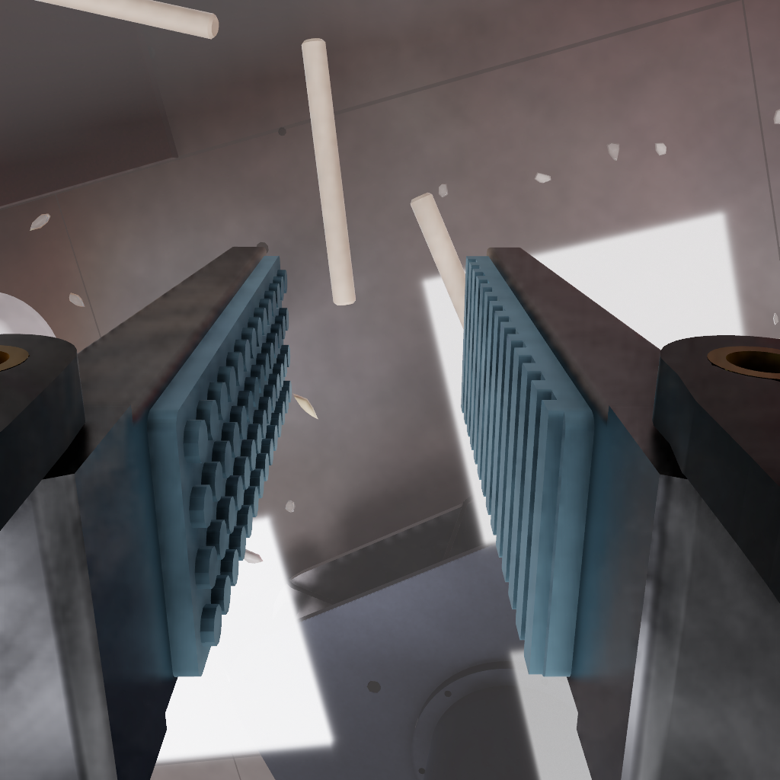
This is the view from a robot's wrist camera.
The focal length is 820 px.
How far is the fingertip position from the short stick at pixel (446, 271)?
Options: 1.5 in | 2.6 in | 0.8 in
1.5 in
How far is the fingertip position from the short tan stick at pixel (324, 120)?
Options: 2.0 in | 3.4 in | 1.2 in
2.0 in
How far is the fingertip position from the surface at (441, 235)?
Options: 0.8 in | 1.5 in
1.5 in
